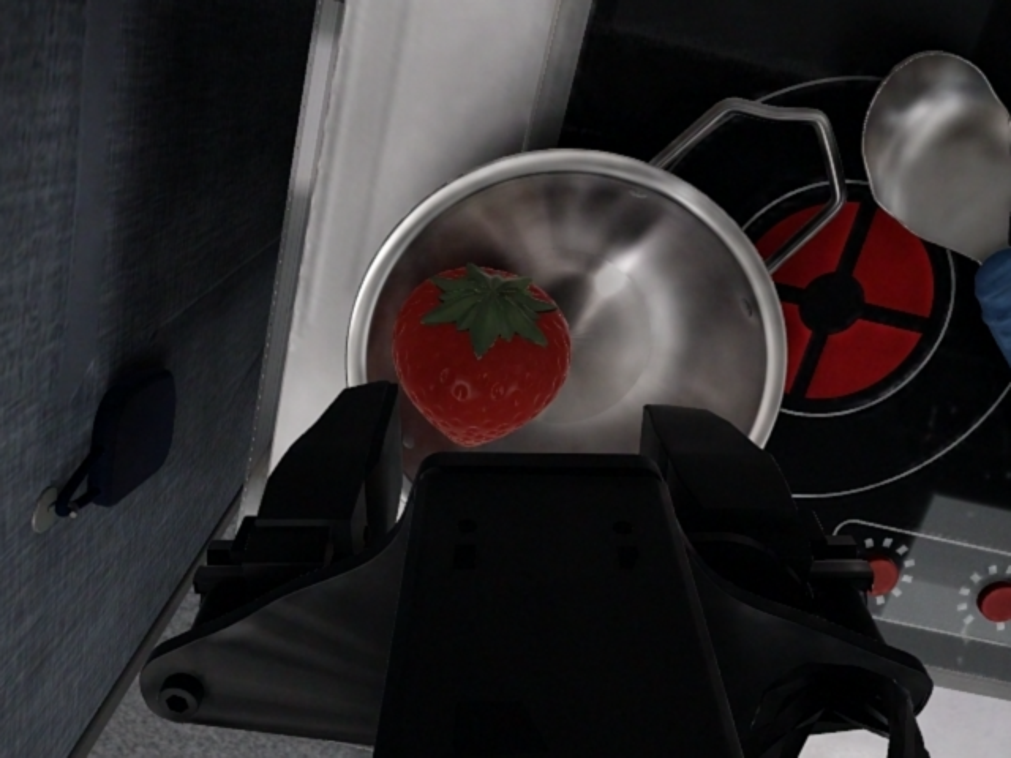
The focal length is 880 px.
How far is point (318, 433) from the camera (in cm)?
14.8
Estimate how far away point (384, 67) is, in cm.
20.8
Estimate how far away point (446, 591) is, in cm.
8.2
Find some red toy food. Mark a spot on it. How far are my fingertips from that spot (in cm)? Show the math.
Where the fingertips would meet: at (524, 442), depth ≈ 17.4 cm
Red toy food: at (501, 338), depth ≈ 18.8 cm
Forward = object depth - fingertip depth = 18.8 - 17.4 = 1.4 cm
Right of the fingertips ≈ -0.5 cm
Down from the fingertips ≈ -2.1 cm
Distance = √(forward² + right² + down²) = √(1.4² + (-0.5)² + (-2.1)²) = 2.6 cm
